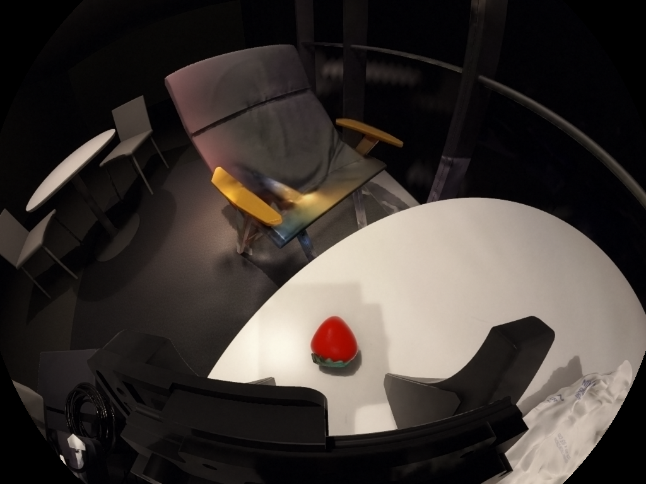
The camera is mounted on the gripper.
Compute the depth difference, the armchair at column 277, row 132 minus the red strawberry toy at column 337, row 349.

Roughly 77.8 centimetres

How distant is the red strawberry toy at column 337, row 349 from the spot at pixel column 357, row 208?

Roughly 102.8 centimetres

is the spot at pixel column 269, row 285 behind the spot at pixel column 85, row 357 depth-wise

Yep

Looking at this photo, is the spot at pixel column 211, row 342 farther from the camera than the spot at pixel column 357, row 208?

Nope

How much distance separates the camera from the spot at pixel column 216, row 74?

Roughly 69.1 centimetres

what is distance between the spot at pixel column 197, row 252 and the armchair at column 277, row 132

Roughly 82.1 centimetres

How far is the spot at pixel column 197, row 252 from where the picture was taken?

Roughly 124.7 centimetres

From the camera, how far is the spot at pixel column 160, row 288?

Roughly 108.4 centimetres

